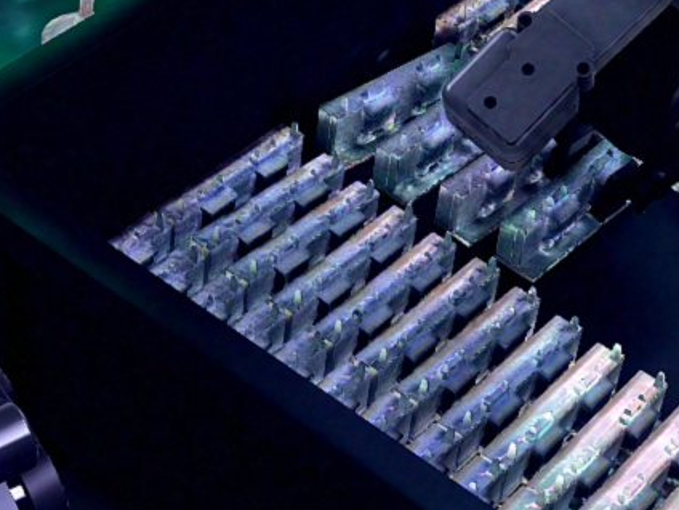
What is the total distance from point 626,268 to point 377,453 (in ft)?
0.977

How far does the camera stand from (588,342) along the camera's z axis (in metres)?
0.969

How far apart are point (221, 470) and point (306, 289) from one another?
131 mm

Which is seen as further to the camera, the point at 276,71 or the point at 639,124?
the point at 276,71

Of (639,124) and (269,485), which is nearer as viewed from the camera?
(269,485)

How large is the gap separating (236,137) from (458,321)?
0.147m

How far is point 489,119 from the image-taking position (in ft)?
2.696

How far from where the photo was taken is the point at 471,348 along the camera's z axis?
92.2cm

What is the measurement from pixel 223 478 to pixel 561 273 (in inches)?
9.26

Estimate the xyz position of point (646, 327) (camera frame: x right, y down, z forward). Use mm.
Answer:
(141, 34, 979)

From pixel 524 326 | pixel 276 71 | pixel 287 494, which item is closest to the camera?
pixel 287 494

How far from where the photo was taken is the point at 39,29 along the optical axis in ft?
3.707

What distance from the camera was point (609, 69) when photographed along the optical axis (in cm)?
94.1

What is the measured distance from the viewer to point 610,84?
3.100 feet

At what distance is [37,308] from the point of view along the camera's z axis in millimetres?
863

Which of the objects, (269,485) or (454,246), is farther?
(454,246)

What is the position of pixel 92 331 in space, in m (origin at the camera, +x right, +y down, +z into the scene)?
(-0.098, 0.030, 0.844)

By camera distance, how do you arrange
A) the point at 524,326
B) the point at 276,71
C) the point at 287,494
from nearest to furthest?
the point at 287,494, the point at 524,326, the point at 276,71

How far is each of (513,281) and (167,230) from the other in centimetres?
16.4

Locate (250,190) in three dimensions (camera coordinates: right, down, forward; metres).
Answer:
(-0.042, -0.031, 1.000)

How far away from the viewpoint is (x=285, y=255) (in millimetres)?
951

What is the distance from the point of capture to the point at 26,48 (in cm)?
111.8

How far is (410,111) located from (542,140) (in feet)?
0.769
